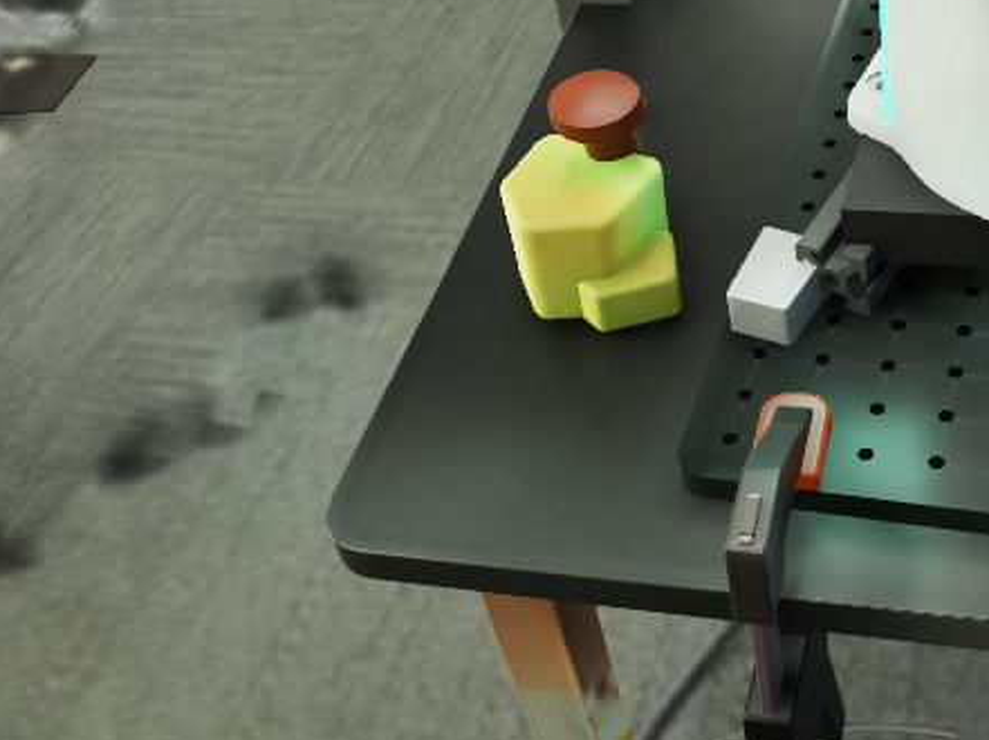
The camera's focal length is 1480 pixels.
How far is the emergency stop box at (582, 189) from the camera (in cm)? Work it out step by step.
True size ≈ 10.9 cm
Opposite edges: (558, 84), (615, 329)
Size in pixels = √((615 - 558)² + (329 - 84)²) = 252 px
Distance from the camera = focal length × true size / size in pixels = 1480 × 10.9 / 252 = 64.0 cm
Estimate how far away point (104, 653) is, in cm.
167.8
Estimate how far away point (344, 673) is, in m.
1.600
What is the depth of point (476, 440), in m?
0.621
